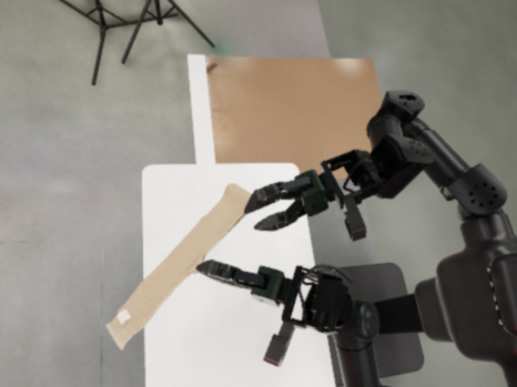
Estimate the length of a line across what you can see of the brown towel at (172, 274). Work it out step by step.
Physical span ≈ 40.0 cm
Edge pixels: (114, 339), (247, 191)
Apparent span = sqrt((247 - 114)^2 + (339 - 191)^2) = 199 px
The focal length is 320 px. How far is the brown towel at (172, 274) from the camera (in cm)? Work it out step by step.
Depth = focal length * physical span / apparent span = 320 * 40.0 / 199 = 64.3 cm
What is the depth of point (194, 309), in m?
1.056
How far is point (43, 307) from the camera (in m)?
1.669
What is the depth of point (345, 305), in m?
0.572
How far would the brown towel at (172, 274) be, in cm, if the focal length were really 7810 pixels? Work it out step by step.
Depth = focal length * physical span / apparent span = 7810 * 40.0 / 199 = 1569.8 cm
